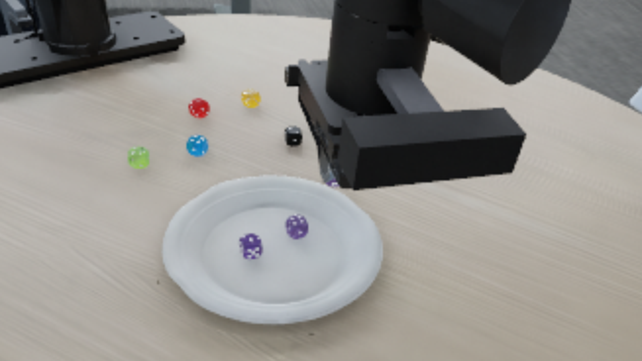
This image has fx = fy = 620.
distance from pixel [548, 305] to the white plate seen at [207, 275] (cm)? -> 25.2 cm
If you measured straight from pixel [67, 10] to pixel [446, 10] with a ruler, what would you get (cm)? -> 45.2 cm
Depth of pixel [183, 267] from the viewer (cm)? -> 43.9 cm
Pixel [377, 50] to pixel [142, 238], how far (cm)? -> 24.0 cm
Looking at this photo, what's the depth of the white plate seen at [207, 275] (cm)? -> 44.5 cm
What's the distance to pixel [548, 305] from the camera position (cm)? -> 44.6 cm
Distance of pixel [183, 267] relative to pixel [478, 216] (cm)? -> 24.7 cm
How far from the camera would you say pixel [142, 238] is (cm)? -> 47.7 cm
